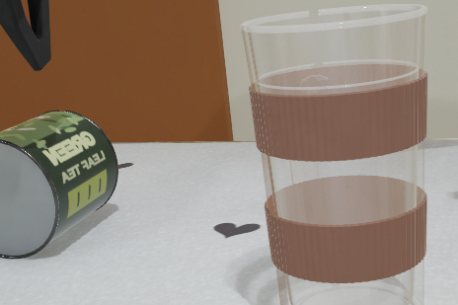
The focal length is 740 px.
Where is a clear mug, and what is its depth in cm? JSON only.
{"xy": [324, 78], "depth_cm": 26.2}
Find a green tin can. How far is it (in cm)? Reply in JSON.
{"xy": [45, 197], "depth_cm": 41.7}
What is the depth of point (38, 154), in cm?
41.6
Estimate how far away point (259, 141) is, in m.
0.293
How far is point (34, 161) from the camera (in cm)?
40.9
